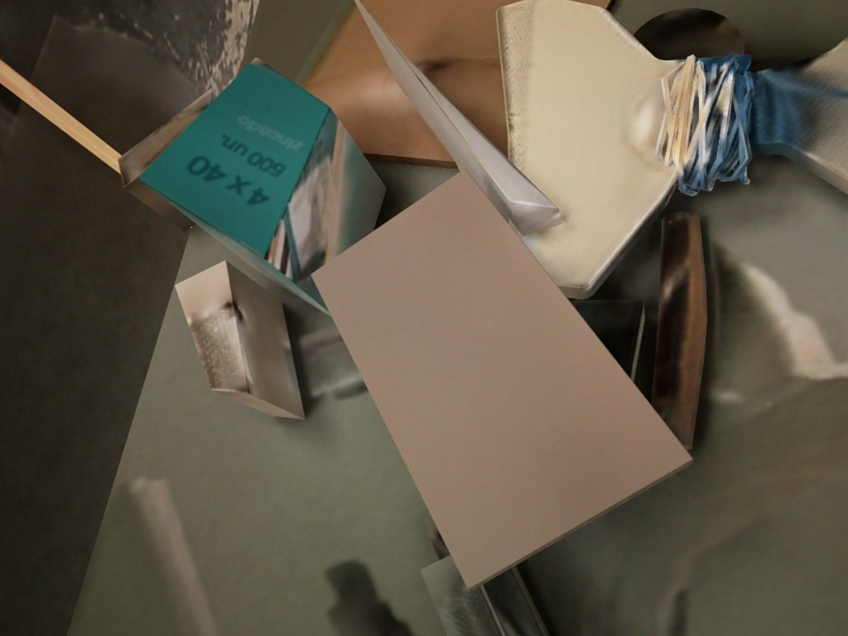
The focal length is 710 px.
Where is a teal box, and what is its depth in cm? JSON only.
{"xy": [266, 154], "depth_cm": 43.0}
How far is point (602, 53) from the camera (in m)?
0.446
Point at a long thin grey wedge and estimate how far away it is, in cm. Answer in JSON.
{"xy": [528, 205], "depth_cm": 38.9}
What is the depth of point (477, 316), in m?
0.365
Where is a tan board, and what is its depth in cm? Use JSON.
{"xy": [511, 428], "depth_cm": 34.0}
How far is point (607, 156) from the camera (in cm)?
42.1
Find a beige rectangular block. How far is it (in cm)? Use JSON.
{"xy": [251, 366], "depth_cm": 43.7}
